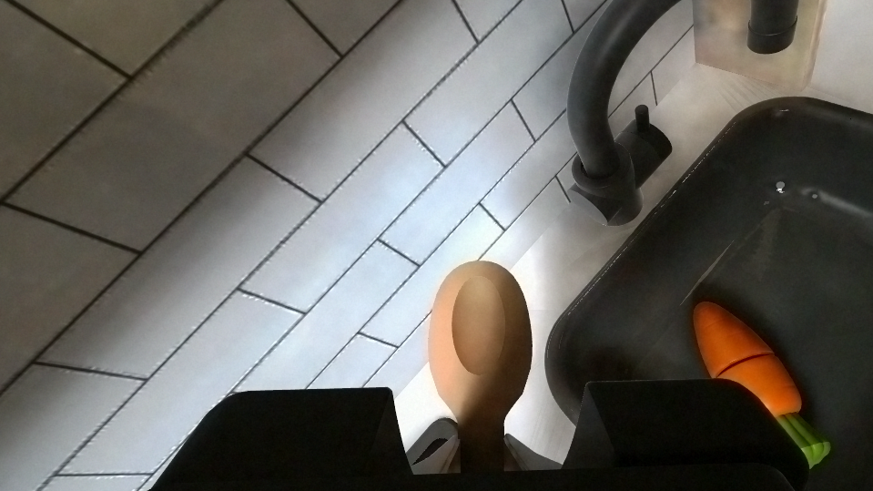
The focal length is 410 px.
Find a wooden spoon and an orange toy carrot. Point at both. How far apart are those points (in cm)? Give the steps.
Wooden spoon: pixel (482, 352), depth ≈ 14.3 cm
Orange toy carrot: pixel (722, 340), depth ≈ 23.3 cm
Difference in the image plane ≈ 13.7 cm
Depth difference = 23.3 − 14.3 = 9.0 cm
Straight-line distance = √(difference in the image plane² + depth difference²) = √(13.7² + 9.0²) = 16.4 cm
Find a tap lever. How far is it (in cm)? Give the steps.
Position in the image: (659, 142)
Edge pixels: (633, 119), (671, 148)
Span in pixels = √((671 − 633)² + (148 − 119)²) = 48 px
Real span ≈ 2.9 cm
Depth = focal length × real span ÷ span in pixels = 410 × 2.9 ÷ 48 = 24.8 cm
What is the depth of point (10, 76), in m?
0.104
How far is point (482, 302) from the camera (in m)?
0.147
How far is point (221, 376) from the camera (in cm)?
18.6
